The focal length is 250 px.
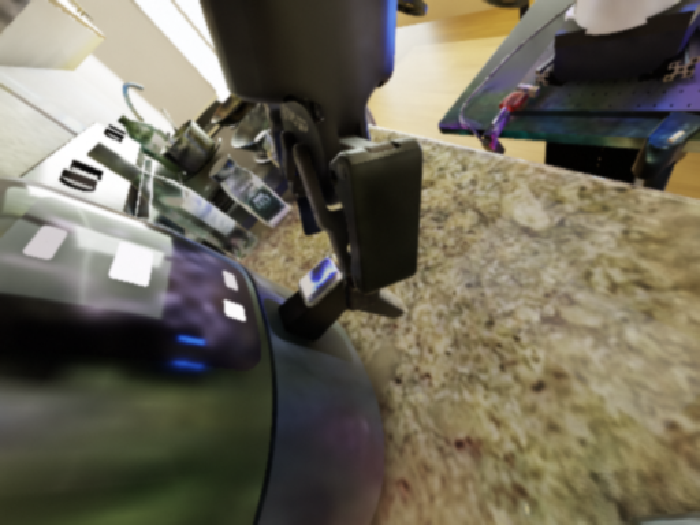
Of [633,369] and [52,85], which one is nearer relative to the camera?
[633,369]

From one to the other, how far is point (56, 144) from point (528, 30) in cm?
139.7

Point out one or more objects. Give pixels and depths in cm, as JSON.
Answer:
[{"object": "small container", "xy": [270, 215], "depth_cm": 55.5}, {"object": "clear bottle", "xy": [208, 227], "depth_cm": 49.4}]

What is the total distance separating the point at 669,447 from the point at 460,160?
366 millimetres

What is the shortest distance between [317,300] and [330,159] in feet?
0.369

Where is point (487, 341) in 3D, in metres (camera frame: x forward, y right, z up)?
(0.260, 0.141, -0.081)

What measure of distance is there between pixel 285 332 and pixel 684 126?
0.636 metres

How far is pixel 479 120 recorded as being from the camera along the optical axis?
2.014 ft

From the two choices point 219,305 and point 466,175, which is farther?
point 466,175

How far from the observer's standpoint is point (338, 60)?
8.5 cm

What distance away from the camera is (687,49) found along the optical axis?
0.405 m

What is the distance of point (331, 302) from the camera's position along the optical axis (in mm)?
202

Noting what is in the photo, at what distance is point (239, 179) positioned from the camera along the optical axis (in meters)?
0.493

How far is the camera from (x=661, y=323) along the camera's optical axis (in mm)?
205

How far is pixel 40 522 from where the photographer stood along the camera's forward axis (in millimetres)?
74

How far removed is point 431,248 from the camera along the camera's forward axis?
34.6 cm

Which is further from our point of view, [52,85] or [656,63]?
[52,85]

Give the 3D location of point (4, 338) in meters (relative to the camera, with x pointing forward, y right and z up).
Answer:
(0.083, -0.113, -0.025)
